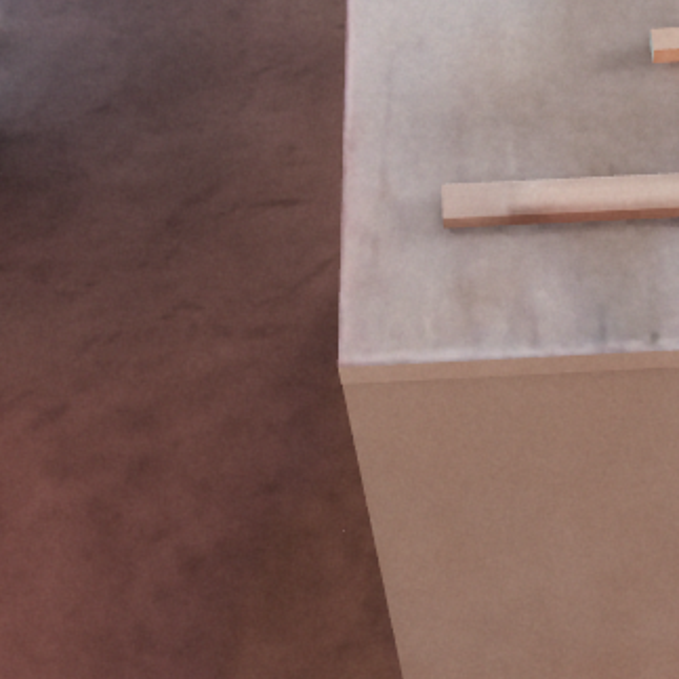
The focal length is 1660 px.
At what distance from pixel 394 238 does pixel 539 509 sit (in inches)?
8.40

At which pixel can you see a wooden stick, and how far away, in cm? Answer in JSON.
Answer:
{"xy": [539, 209], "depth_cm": 97.7}

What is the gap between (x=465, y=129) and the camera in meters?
1.032

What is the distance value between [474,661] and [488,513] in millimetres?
222

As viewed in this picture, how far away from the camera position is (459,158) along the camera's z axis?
1.019 m

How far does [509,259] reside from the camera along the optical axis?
97.0 cm

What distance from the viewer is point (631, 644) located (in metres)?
1.240

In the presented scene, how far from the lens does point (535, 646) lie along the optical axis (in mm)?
1241

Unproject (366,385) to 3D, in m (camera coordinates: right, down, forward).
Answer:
(0.016, 0.026, 0.957)

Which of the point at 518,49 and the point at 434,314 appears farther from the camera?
the point at 518,49

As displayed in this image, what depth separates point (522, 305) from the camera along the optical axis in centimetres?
95.0

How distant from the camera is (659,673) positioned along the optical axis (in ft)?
4.208

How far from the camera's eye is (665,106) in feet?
3.373

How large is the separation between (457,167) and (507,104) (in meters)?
0.061

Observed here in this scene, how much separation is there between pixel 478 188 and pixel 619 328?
12.7 cm

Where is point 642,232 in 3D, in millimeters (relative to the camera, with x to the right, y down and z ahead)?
(179, -63, 972)
